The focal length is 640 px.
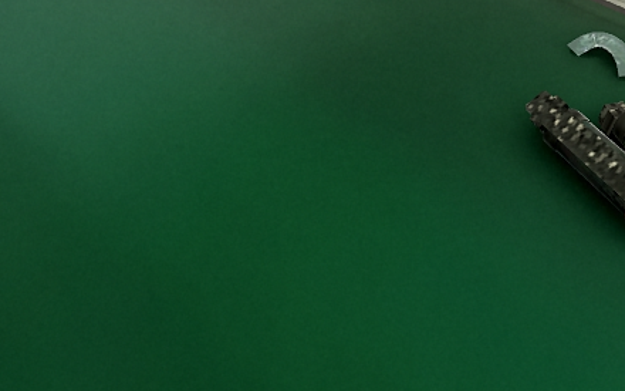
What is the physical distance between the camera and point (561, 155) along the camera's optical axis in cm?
25.7

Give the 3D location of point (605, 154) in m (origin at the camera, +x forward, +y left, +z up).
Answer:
(0.239, -0.107, 0.015)

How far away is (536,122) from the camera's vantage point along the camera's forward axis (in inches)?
10.18

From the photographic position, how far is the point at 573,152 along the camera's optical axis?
0.25 meters

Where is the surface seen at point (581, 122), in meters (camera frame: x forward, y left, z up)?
(0.247, -0.102, 0.028)

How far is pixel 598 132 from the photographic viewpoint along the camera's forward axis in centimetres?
24.8

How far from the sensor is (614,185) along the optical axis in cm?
23.4

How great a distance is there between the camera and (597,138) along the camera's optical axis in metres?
0.24

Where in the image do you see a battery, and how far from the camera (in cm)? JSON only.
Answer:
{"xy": [588, 151], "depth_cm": 24.3}

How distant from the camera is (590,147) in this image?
243 millimetres

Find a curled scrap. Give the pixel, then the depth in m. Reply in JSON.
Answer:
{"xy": [618, 53], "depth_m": 0.300}

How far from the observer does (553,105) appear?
0.26m
